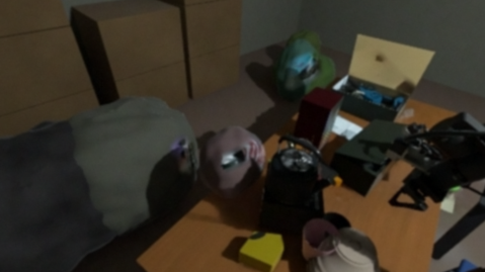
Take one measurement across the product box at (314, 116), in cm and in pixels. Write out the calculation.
Actual size ≈ 17.3 cm
Opposite edges: (298, 111), (333, 123)
Size in the image = sqrt((333 - 298)^2 + (123 - 111)^2) = 37 px
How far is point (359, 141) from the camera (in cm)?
103.9
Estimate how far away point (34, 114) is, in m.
1.582
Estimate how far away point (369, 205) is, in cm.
96.1
